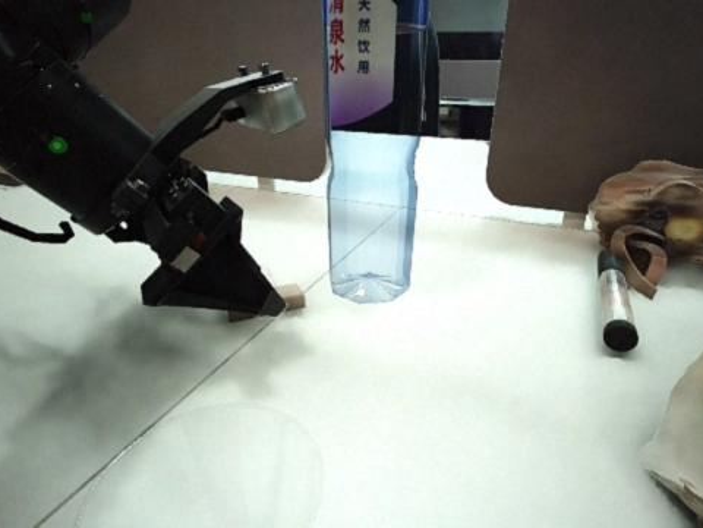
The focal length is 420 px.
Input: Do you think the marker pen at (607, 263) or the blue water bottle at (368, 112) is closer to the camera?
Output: Pretty sure it's the blue water bottle.
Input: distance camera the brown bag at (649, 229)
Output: 13 inches, roughly.
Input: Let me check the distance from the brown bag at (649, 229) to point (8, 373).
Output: Looks like 18 inches.
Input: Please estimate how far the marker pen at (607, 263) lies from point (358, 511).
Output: Approximately 11 inches.
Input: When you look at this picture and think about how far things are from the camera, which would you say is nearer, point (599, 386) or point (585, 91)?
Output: Point (599, 386) is closer.
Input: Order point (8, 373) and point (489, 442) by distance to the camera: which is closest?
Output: Point (489, 442) is nearer.
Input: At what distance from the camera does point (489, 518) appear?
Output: Somewhere near 6 inches.
